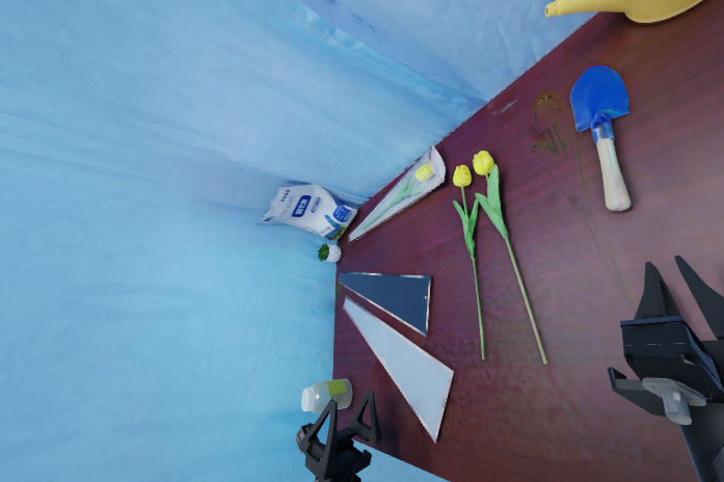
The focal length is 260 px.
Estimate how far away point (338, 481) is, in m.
0.40
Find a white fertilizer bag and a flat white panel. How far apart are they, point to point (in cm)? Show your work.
White fertilizer bag: at (305, 201), depth ≈ 83.4 cm
Flat white panel: at (409, 369), depth ≈ 51.8 cm
Difference across the image ≈ 45.5 cm
Depth difference = 83.4 − 51.8 = 31.6 cm
Distance = √(difference across the image² + depth difference²) = √(45.5² + 31.6²) = 55.4 cm
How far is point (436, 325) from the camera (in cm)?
49.3
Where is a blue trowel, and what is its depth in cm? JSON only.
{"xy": [594, 95], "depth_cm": 36.0}
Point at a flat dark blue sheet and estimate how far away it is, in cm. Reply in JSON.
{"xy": [375, 288], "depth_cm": 68.2}
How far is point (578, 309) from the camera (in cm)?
32.1
